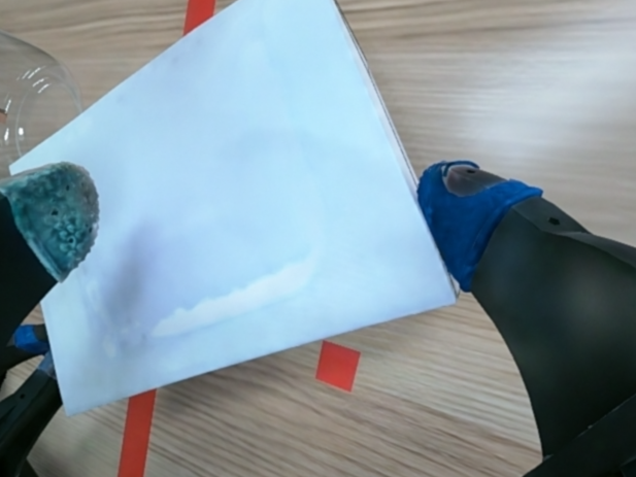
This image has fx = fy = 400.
Prompt: Is the gripper pointing at the spot at pixel (163, 165) tightly enough, meaning within 2 cm? Answer in JSON.
Response: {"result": false}

Prompt: sideways offset the spot at pixel (622, 156) vs gripper
Report lengths in cm. Answer in JSON. Positive means right.
Response: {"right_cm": 13.3}

Prompt: Along the approach vector, what's the offset from the TCP to the spot at pixel (163, 165) (cm)? Answer in JSON.
Response: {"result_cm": 1.8}

